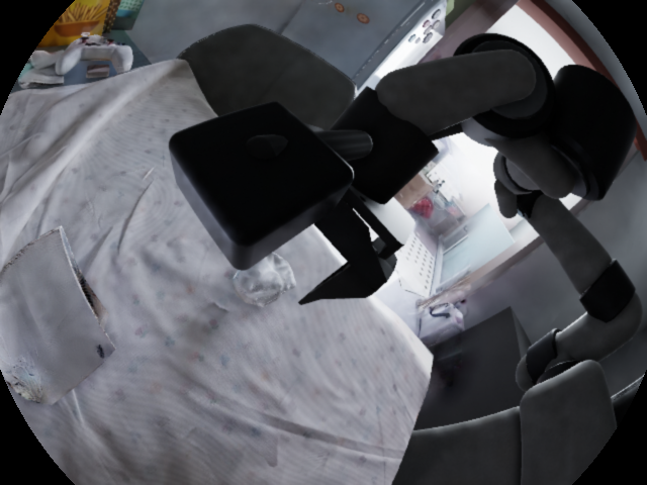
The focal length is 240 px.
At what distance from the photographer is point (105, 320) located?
105mm

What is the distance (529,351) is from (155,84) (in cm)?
76.5

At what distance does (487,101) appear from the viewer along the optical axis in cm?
7.2

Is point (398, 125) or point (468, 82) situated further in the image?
point (398, 125)

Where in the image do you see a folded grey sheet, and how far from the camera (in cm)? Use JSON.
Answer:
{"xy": [62, 295], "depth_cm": 7.6}

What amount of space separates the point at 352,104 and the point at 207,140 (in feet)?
0.293

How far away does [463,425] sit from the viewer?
0.256m

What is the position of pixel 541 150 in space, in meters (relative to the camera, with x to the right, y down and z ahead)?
(0.109, -0.046, 0.078)

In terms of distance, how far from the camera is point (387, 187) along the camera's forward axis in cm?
12.2

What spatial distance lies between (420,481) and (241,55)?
96.2 cm

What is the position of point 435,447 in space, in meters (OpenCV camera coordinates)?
(0.184, 0.337, 0.261)

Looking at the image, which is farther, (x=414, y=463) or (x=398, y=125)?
(x=414, y=463)

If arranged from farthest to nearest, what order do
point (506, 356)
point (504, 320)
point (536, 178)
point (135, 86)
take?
point (504, 320), point (506, 356), point (135, 86), point (536, 178)

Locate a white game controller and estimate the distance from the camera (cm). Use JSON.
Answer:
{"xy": [125, 58], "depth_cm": 21.5}

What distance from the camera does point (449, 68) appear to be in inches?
2.86

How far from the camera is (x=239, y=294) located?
181mm

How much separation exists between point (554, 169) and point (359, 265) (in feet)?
0.392

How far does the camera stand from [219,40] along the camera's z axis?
0.402 meters

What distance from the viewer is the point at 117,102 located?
188mm
